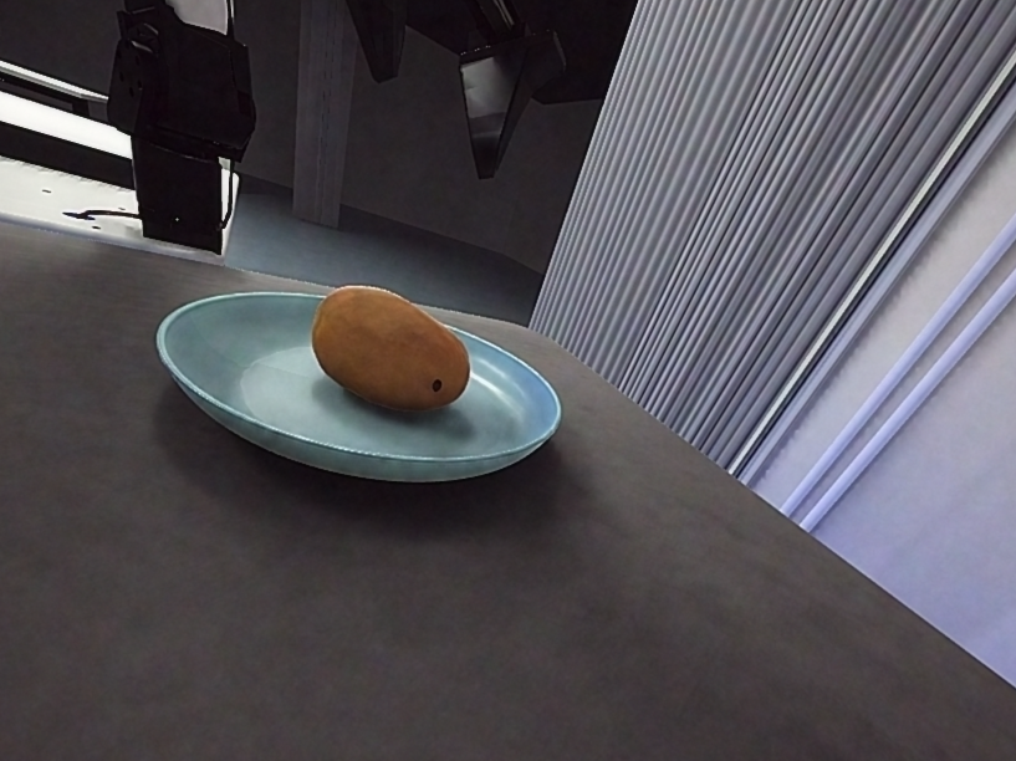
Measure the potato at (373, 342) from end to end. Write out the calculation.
Physical size ~ 8.5 cm
Opposite edges: (316, 311), (463, 392)
Size in the image = sqrt((463 - 316)**2 + (392 - 311)**2) = 168 px
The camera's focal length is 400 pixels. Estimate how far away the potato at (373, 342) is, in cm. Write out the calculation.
Distance = focal length * physical size / size in the image = 400 * 8.5 / 168 = 20.2 cm
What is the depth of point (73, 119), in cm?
54.4
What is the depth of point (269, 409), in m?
0.184
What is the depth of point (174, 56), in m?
0.286
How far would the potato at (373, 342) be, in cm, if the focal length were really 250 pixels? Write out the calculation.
Distance = focal length * physical size / size in the image = 250 * 8.5 / 168 = 12.6 cm
